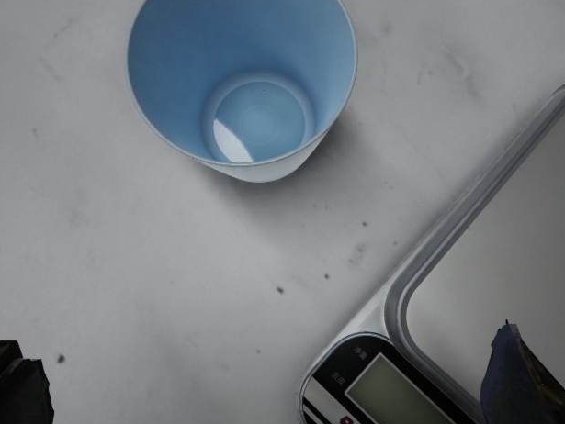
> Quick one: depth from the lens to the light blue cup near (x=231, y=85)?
9.2 in.
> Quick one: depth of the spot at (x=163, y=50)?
7.1 in.
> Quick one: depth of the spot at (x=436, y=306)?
7.3 in.
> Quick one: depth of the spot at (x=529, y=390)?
3.6 in.
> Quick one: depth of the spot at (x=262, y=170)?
6.5 in.
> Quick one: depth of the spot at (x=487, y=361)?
7.2 in.
